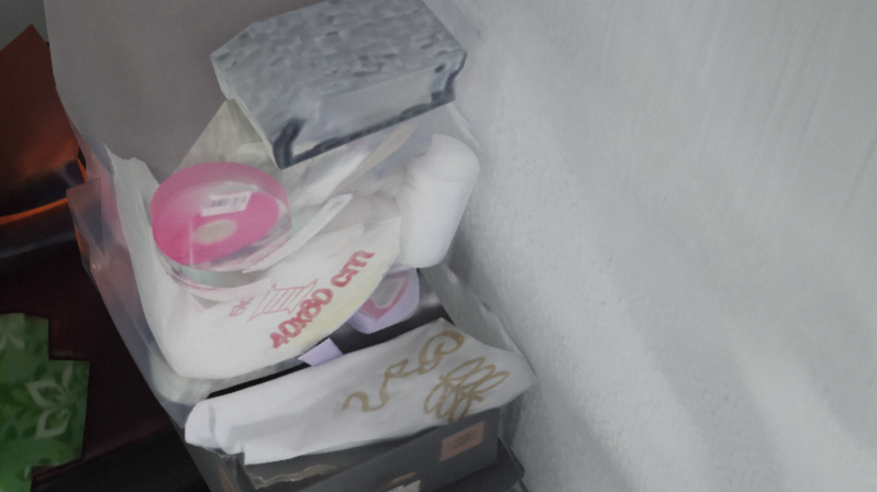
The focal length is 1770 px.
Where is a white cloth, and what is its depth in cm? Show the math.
Pixel: (441, 388)
Endpoints: (198, 446), (506, 351)
Apparent size = √((506 − 198)² + (446 − 351)²) = 322 px
Actual size ≈ 25.7 cm
Depth = focal length × actual size / apparent size = 1770 × 25.7 / 322 = 141.3 cm
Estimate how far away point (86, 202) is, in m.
1.46
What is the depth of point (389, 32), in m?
1.23
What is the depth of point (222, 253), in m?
1.23
